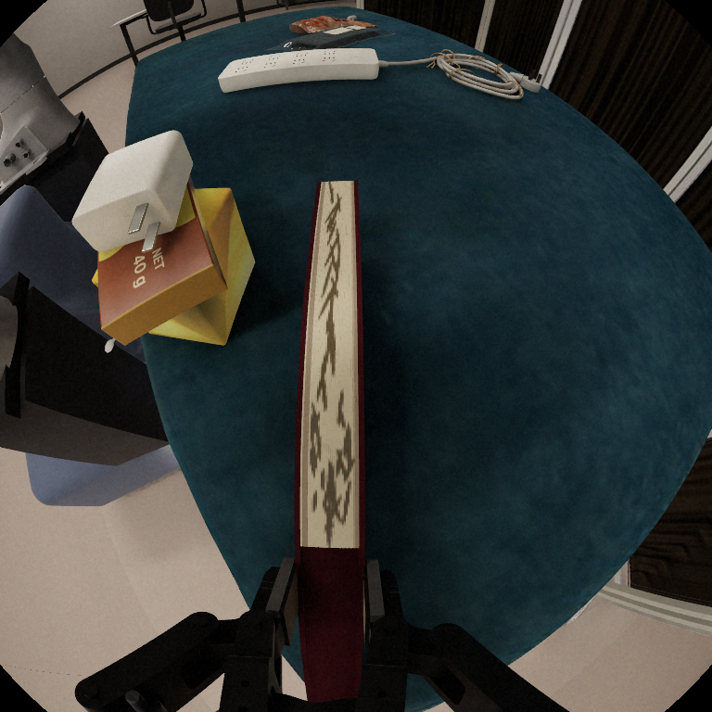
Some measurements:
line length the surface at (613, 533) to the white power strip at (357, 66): 58.3 centimeters.
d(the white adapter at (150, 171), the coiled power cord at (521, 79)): 61.5 centimeters.
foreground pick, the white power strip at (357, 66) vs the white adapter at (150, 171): The white adapter.
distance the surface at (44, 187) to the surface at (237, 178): 53.6 centimeters.
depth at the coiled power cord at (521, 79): 36.9 centimeters.
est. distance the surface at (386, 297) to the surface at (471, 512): 14.9 centimeters.
